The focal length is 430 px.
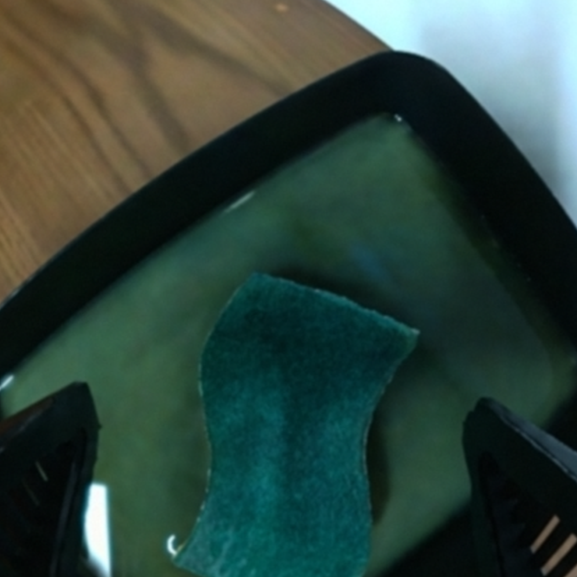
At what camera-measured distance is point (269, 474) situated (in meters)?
0.14

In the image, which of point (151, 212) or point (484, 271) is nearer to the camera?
point (151, 212)

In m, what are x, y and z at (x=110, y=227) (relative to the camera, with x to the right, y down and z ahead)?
(-0.064, -0.023, 0.144)

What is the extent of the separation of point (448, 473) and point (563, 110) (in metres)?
0.17

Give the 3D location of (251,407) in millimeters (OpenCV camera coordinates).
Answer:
(-13, 40, 140)

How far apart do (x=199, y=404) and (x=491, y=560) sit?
12.2cm

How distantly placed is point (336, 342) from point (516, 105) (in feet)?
0.47

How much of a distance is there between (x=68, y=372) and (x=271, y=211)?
0.364ft

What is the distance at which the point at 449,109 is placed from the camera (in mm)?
166

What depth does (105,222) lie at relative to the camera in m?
0.14

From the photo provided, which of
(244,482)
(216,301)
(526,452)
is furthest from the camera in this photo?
(216,301)

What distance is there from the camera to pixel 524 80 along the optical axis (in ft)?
0.52

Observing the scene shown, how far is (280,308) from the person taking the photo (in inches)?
5.81

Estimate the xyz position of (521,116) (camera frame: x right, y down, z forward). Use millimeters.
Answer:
(110, -86, 174)

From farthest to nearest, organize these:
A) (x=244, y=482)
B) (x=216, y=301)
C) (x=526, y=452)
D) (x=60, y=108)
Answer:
(x=60, y=108)
(x=216, y=301)
(x=244, y=482)
(x=526, y=452)

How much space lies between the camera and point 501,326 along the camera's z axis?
17.2 cm

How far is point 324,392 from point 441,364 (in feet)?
0.19

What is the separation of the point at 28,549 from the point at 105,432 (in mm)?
94

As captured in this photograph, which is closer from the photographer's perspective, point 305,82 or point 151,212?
point 151,212

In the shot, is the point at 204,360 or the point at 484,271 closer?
the point at 204,360

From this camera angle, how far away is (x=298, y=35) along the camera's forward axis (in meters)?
0.21

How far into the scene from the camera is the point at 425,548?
0.490 ft

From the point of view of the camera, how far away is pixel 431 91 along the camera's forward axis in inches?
6.60
